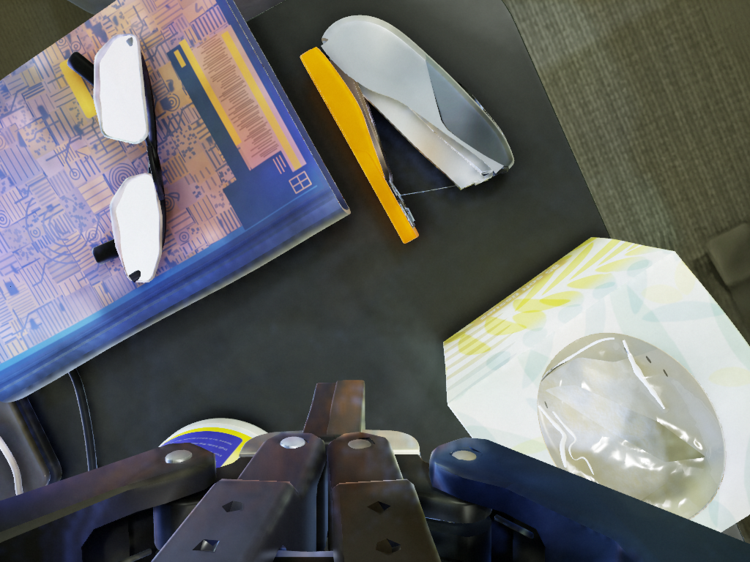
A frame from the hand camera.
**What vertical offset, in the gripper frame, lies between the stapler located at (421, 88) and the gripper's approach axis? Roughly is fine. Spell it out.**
up by five inches

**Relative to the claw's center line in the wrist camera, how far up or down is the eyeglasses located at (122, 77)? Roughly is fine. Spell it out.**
up by five inches

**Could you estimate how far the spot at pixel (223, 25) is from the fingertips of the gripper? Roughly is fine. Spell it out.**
ten inches

